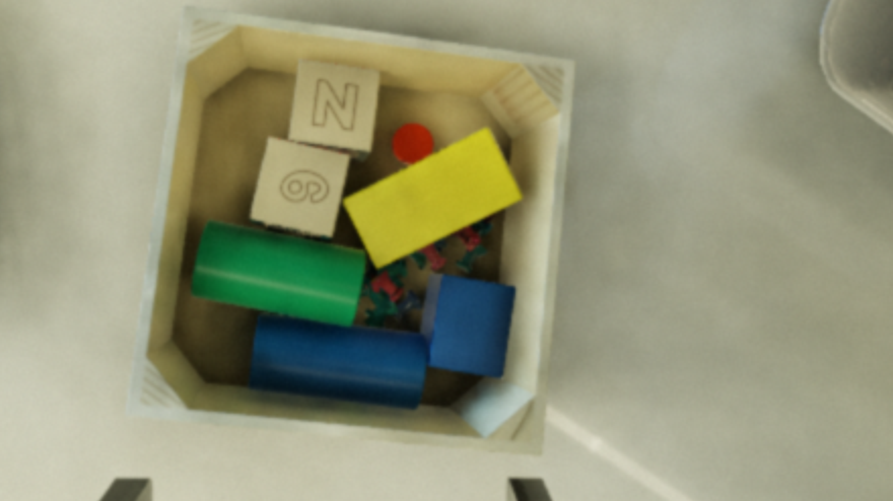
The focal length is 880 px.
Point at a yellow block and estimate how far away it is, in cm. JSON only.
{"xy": [390, 211], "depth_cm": 30.7}
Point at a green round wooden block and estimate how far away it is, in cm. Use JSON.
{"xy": [293, 282], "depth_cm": 29.7}
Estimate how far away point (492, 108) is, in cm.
34.4
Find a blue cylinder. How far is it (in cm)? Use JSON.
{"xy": [376, 360], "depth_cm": 30.6}
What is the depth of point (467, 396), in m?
0.329
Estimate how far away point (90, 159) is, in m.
0.334
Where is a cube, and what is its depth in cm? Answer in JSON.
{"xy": [319, 104], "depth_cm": 31.1}
